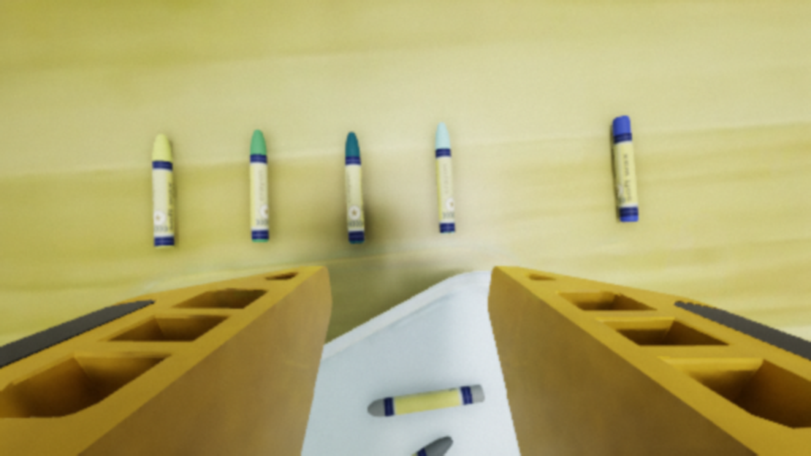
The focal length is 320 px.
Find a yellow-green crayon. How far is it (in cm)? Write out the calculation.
Position in the image: (159, 162)
Edges: (161, 134), (164, 246)
Apparent size = sqrt((164 - 161)^2 + (246 - 134)^2) = 112 px
Actual size: about 7.1 cm
Distance = focal length * actual size / apparent size = 320 * 7.1 / 112 = 20.3 cm
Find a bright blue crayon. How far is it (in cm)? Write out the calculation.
Position in the image: (626, 149)
Edges: (620, 115), (629, 221)
Apparent size = sqrt((629 - 620)^2 + (221 - 115)^2) = 106 px
Actual size: about 6.9 cm
Distance = focal length * actual size / apparent size = 320 * 6.9 / 106 = 20.8 cm
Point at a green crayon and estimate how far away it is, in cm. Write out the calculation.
Position in the image: (260, 162)
Edges: (259, 130), (259, 242)
Apparent size = 242 - 130 = 112 px
Actual size: about 7.2 cm
Distance = focal length * actual size / apparent size = 320 * 7.2 / 112 = 20.6 cm
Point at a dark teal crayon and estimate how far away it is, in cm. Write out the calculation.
Position in the image: (354, 189)
Edges: (351, 131), (356, 243)
Apparent size = sqrt((356 - 351)^2 + (243 - 131)^2) = 112 px
Actual size: about 7.2 cm
Distance = focal length * actual size / apparent size = 320 * 7.2 / 112 = 20.6 cm
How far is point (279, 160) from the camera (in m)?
0.209
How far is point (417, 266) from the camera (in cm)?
20.8
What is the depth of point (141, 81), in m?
0.209
